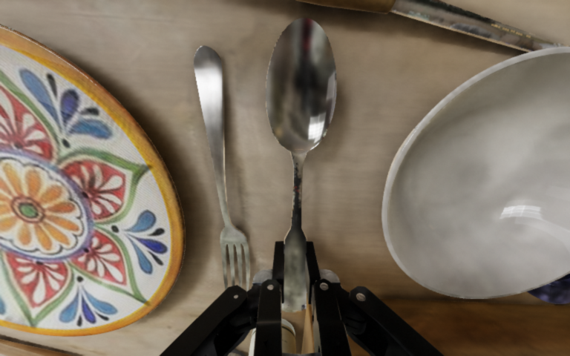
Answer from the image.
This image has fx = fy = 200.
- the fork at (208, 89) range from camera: 13.6 cm
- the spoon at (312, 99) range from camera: 11.9 cm
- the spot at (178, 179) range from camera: 16.1 cm
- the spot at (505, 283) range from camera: 13.0 cm
